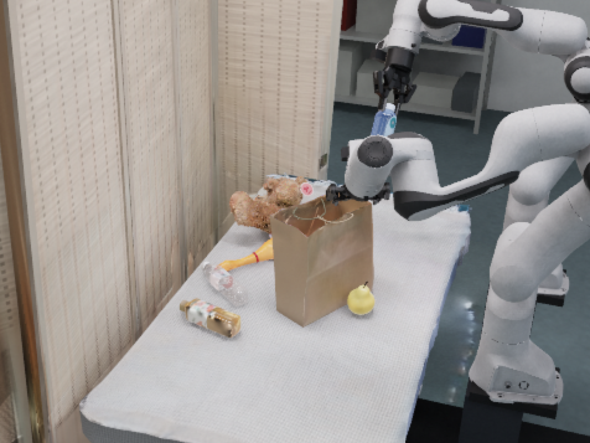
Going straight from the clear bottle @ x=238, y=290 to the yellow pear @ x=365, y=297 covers 1.1ft.
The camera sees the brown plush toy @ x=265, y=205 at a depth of 8.8ft.
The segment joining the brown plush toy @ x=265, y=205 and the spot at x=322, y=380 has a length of 2.3ft.
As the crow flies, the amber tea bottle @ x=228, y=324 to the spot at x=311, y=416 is 1.2ft.
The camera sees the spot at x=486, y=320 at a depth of 6.7ft.
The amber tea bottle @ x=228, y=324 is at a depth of 7.4ft.
